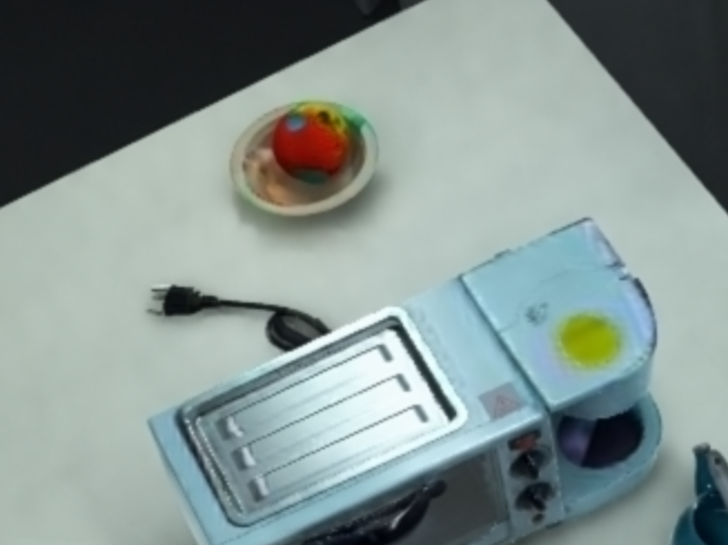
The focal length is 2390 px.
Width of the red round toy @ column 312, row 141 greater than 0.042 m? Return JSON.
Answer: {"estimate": true}
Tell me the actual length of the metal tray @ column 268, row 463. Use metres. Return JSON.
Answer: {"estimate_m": 0.23}
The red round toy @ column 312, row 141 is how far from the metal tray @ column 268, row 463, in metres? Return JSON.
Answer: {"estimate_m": 0.51}
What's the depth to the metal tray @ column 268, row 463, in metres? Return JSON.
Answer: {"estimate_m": 2.11}
